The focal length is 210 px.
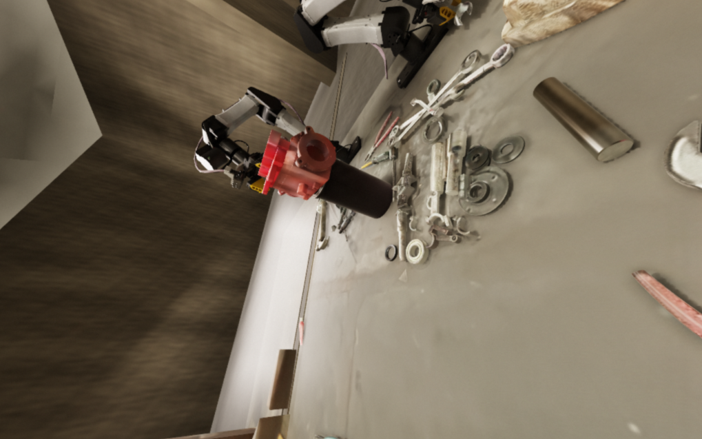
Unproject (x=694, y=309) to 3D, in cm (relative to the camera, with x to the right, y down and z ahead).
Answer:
(26.8, 7.0, 16.7)

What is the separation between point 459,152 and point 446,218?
0.131 metres

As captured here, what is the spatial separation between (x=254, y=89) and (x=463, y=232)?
2.871ft

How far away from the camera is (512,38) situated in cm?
38.0

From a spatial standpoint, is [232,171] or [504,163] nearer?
[504,163]

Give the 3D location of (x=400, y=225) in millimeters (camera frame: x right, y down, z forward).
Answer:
(115, 11, 496)

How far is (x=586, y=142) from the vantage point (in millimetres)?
249

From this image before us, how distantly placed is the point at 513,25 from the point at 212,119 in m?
0.813

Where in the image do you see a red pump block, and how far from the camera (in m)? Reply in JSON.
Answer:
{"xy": [295, 158], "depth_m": 0.463}

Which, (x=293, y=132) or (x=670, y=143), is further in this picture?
(x=293, y=132)

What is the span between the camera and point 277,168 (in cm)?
47.5

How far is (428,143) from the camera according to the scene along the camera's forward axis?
0.524 m

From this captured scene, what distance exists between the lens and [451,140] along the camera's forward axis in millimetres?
426

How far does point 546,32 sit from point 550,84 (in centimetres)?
12.5

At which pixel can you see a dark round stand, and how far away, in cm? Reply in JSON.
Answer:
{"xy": [369, 201], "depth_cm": 58.5}

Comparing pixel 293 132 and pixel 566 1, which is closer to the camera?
pixel 566 1

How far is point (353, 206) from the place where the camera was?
59.2 centimetres

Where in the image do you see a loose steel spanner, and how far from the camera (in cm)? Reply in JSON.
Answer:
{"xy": [478, 58], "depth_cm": 43.7}

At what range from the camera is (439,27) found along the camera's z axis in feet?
2.004

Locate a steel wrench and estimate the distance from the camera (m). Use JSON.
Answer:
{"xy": [677, 166], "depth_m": 0.199}

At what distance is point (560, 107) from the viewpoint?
0.279 m

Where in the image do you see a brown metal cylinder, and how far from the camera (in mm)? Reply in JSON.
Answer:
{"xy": [556, 94], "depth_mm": 287}
